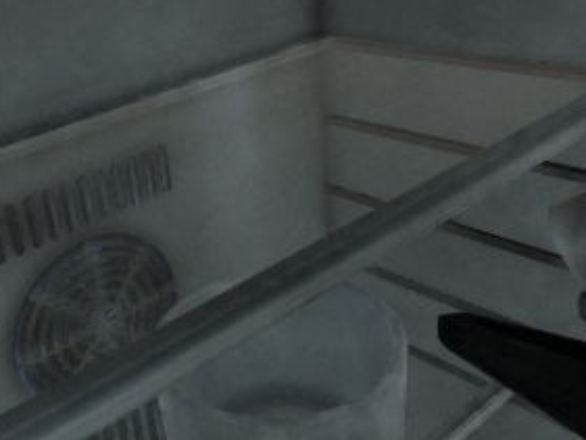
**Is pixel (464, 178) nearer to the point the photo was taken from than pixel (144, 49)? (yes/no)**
yes

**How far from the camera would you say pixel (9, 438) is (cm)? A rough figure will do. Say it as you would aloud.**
eleven centimetres

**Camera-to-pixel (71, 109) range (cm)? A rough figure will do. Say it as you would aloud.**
twenty-seven centimetres

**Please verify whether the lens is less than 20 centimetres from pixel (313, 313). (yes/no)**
no

